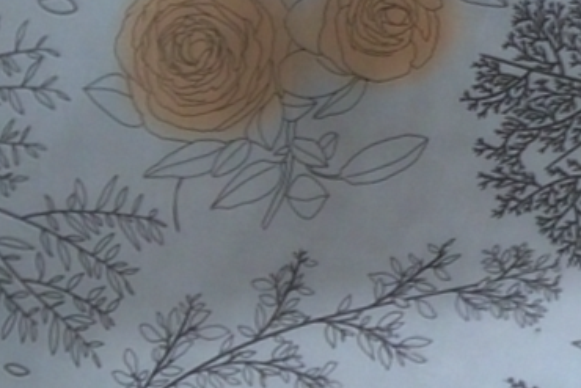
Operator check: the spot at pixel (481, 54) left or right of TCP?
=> For the spot at pixel (481, 54), it's right.
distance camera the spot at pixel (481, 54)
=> Approximately 20.4 cm.
